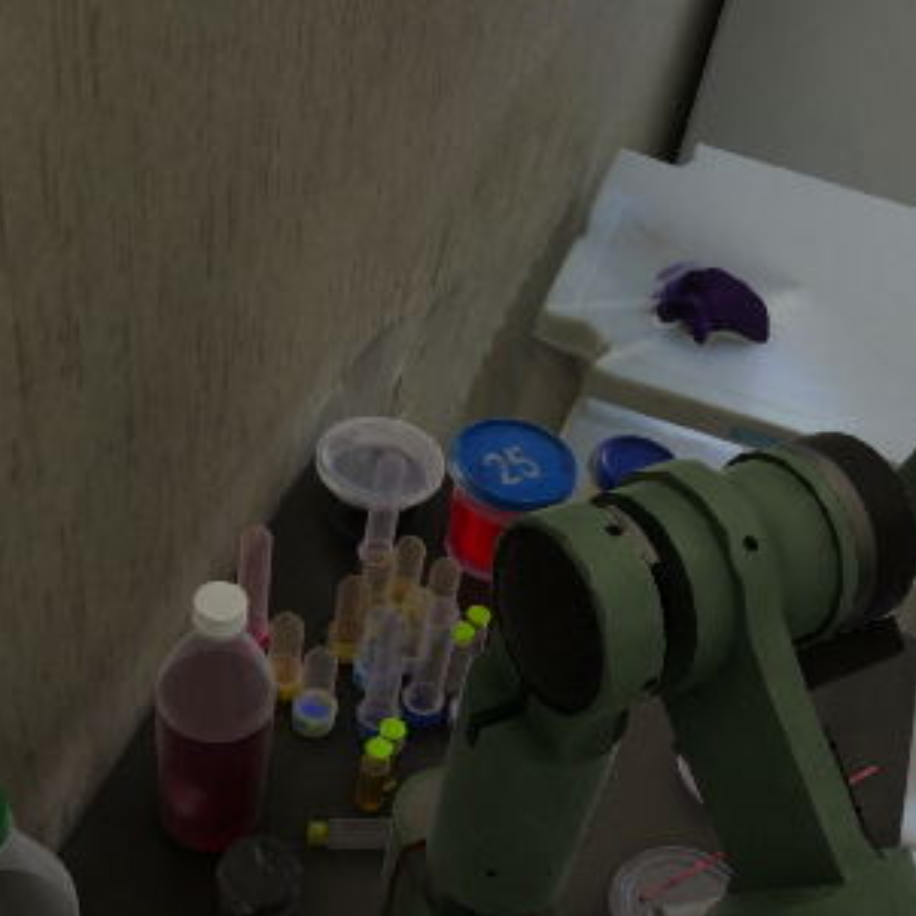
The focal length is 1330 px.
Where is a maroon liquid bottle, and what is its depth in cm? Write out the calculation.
Pixel: (235, 716)
Edges: (158, 731), (270, 731)
Size in pixels = 270 - 158 = 112 px
True size: about 6.5 cm
Depth = focal length * true size / size in pixels = 1330 * 6.5 / 112 = 77.2 cm
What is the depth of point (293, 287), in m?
0.93
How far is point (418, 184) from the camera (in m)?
1.17
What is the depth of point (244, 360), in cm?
88.7
